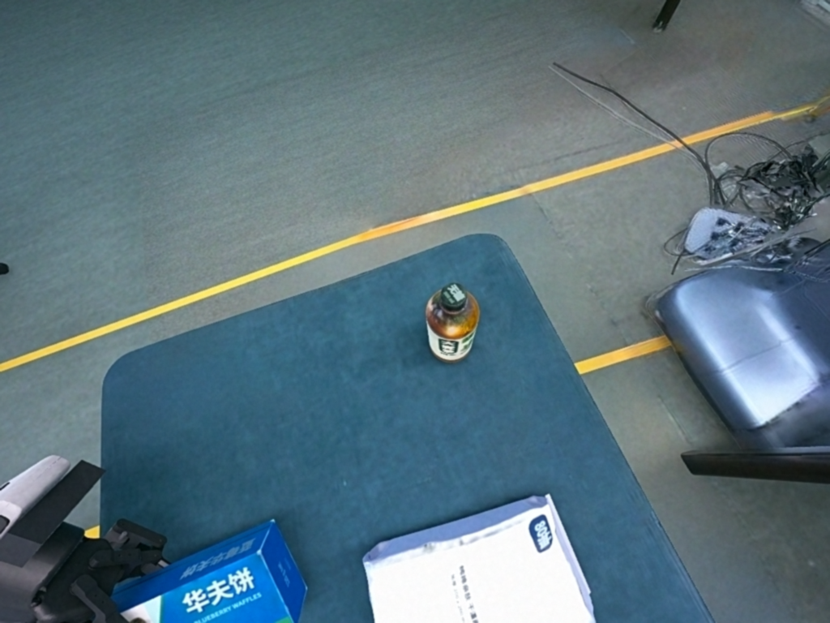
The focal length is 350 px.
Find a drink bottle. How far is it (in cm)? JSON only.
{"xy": [441, 328], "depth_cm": 40.3}
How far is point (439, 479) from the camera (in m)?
0.477
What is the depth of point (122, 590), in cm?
37.7
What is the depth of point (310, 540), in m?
0.460
